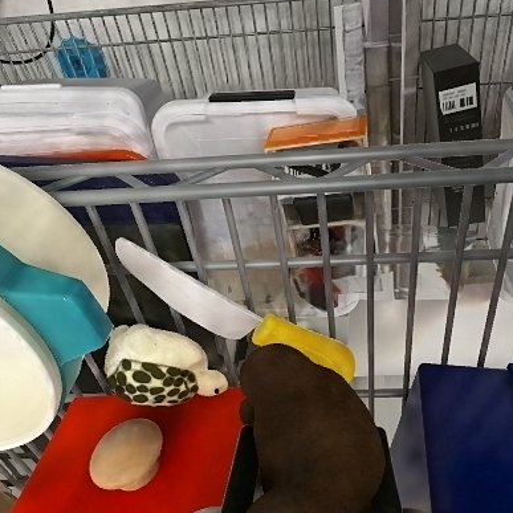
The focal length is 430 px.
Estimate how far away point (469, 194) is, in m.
0.174
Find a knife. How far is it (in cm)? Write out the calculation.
Location: (240, 318)
Opposite edges: (121, 263), (353, 374)
Size in the image = sqrt((353 - 121)**2 + (374 - 263)**2) = 257 px
Actual size ~ 12.3 cm
Depth = focal length * actual size / size in the image = 430 * 12.3 / 257 = 20.6 cm
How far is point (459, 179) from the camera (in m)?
0.164
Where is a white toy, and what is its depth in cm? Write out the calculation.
Location: (170, 370)
Opposite edges: (106, 356), (227, 383)
Size in the image = sqrt((227 - 106)**2 + (383 - 356)**2) = 124 px
Actual size ~ 6.0 cm
Depth = focal length * actual size / size in the image = 430 * 6.0 / 124 = 20.8 cm
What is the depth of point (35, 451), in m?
0.306
